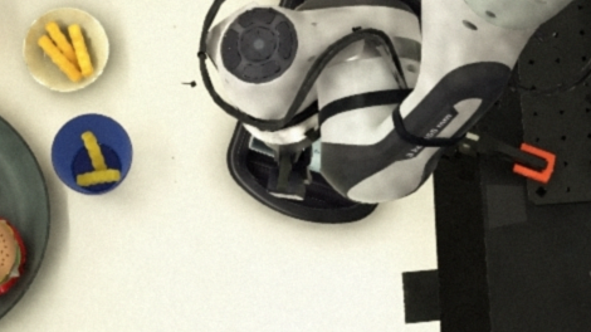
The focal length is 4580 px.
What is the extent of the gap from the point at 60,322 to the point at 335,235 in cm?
27.7

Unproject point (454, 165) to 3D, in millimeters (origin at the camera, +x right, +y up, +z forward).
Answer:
(182, 1, 5222)

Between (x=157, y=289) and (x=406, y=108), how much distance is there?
1.960 feet

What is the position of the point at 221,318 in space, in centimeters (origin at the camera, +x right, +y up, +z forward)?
(-7.1, -14.7, 440.8)

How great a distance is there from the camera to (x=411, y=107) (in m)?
3.88

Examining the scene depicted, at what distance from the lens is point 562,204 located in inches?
173.11

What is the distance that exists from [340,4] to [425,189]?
0.47 meters

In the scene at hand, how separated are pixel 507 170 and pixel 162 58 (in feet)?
1.16

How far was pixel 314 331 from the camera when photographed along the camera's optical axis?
14.451ft

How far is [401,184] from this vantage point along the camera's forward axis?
397.0 centimetres

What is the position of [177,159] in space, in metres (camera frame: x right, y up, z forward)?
(-0.114, 0.007, 4.435)

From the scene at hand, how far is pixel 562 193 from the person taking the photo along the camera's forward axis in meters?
4.39

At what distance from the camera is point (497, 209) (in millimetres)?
4401

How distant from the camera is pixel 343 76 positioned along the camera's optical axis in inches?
156.54

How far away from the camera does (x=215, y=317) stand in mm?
4408

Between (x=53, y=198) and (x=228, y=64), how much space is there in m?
0.51

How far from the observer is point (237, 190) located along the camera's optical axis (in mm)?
4429
